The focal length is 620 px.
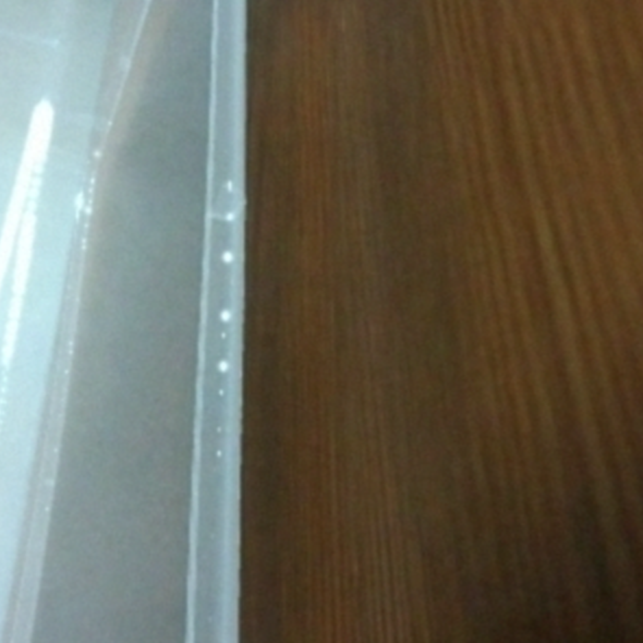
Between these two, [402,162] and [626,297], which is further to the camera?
[402,162]

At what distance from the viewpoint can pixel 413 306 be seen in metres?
0.087

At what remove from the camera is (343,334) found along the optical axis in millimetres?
102

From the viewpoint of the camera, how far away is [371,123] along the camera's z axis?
0.109m

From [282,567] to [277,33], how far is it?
132 millimetres

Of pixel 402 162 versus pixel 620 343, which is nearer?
pixel 620 343

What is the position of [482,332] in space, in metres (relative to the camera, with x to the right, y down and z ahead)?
(0.019, 0.001, 0.073)

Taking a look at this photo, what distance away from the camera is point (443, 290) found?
0.081 m

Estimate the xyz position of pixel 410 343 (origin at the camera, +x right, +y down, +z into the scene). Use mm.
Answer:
(12, 3, 85)

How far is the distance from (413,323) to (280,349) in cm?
4.2

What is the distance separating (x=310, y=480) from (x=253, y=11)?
15.0 centimetres

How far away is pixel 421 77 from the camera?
9.7cm

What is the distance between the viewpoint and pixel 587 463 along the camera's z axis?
5.8 cm

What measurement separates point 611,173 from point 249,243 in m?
0.099

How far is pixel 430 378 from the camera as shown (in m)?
0.080

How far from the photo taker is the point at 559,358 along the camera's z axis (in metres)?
0.063

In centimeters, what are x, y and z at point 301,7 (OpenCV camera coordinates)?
(-0.5, -7.6, 15.3)

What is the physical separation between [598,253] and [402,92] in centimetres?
5.2

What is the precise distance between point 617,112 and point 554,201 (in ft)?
0.034

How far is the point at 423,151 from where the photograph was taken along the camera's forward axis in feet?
0.303
